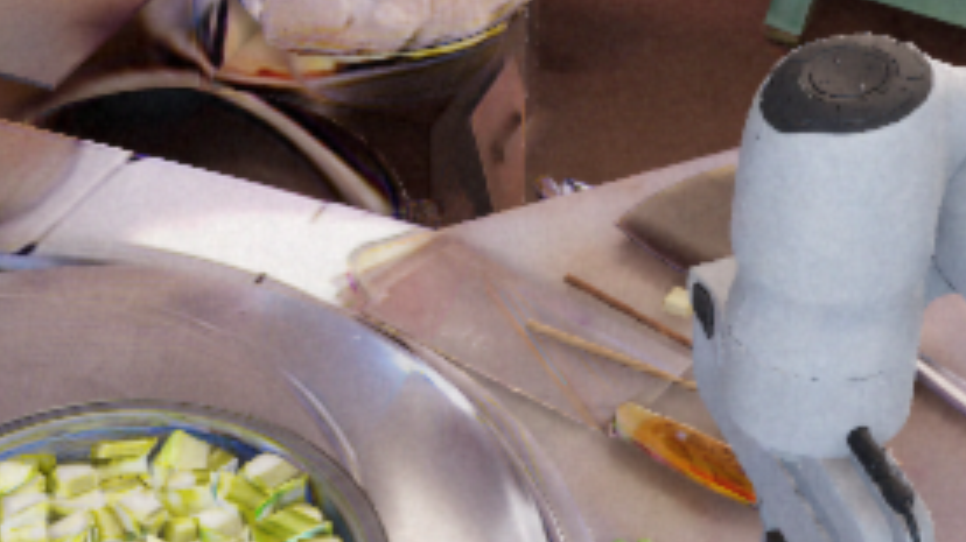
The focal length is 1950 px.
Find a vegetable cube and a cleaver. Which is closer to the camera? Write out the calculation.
Vegetable cube: pixel (201, 452), depth ≈ 90.3 cm
Cleaver: pixel (488, 326), depth ≈ 118.5 cm
Comparison: 90.3 < 118.5
Closer: vegetable cube
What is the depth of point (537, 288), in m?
1.218
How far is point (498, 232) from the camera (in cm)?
127.1
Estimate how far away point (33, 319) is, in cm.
109.8
